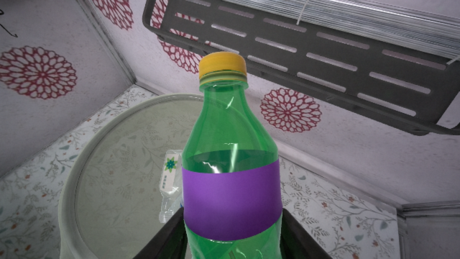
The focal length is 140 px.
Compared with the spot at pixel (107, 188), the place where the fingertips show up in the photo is lower.
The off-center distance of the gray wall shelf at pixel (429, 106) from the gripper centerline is 25.8 centimetres right.
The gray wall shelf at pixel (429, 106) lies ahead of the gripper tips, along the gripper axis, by 12.4 centimetres.
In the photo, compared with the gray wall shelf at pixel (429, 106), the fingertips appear lower.
